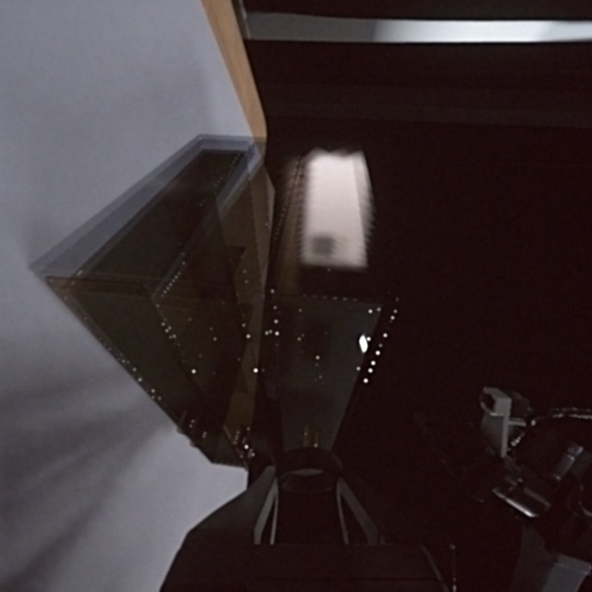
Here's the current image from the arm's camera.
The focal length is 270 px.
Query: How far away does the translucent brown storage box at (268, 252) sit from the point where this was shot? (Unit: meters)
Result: 0.08 meters
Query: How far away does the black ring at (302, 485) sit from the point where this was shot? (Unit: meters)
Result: 0.16 meters
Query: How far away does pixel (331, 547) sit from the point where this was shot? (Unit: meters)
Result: 0.07 meters
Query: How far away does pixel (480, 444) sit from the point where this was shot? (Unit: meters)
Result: 0.37 meters
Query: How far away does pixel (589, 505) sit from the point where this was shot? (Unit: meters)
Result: 1.03 meters
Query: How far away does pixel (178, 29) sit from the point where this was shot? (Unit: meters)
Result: 0.14 meters
